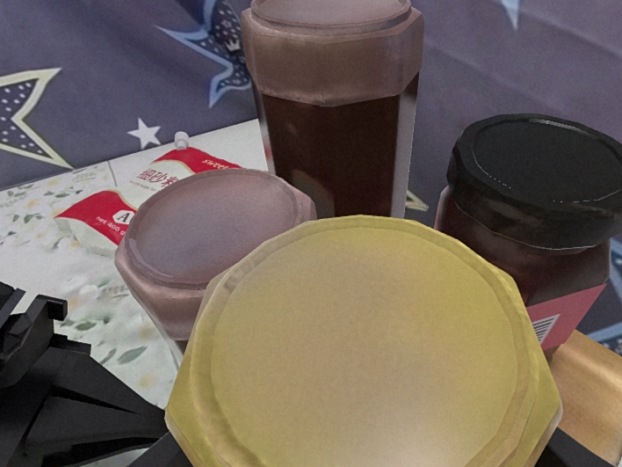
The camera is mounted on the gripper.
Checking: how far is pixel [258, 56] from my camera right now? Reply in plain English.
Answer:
Along the camera's viewing axis, pixel [258, 56] is 0.141 meters out.
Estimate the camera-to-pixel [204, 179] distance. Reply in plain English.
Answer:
The range from the camera to pixel [204, 179] is 0.162 meters.
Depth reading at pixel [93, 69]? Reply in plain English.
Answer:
The camera sees pixel [93, 69] at a depth of 0.530 meters.
